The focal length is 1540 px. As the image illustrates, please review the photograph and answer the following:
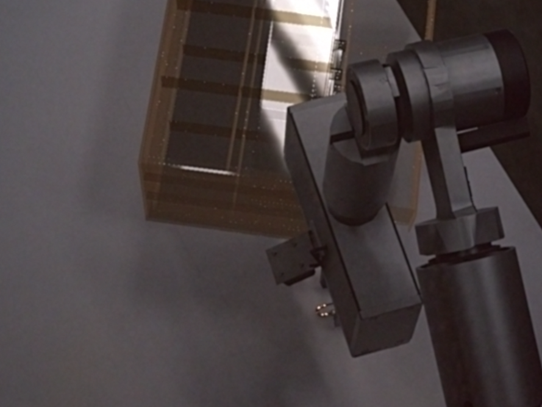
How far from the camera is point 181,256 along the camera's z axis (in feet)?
3.94

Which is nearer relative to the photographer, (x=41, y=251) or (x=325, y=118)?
(x=325, y=118)

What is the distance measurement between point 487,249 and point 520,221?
343mm

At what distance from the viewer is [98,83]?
4.154 ft

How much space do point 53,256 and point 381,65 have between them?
41.6cm

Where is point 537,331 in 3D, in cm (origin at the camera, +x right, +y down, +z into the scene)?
(20.5, 9.8, 118.3)

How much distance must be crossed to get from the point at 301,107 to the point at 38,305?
0.28 metres

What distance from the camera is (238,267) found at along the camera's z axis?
1199 millimetres

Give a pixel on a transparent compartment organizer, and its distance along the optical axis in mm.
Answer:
[377,50], 1232 mm

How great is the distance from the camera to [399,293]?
987 mm

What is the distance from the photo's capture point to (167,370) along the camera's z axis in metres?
1.16

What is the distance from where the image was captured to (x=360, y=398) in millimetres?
1156

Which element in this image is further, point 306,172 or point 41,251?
point 41,251

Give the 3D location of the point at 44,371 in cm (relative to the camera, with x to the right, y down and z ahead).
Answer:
(-17.0, 12.7, 115.9)

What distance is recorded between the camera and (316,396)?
115.6 centimetres

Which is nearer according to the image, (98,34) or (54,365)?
(54,365)

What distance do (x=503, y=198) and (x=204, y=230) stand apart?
24.0 centimetres

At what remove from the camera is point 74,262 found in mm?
1197
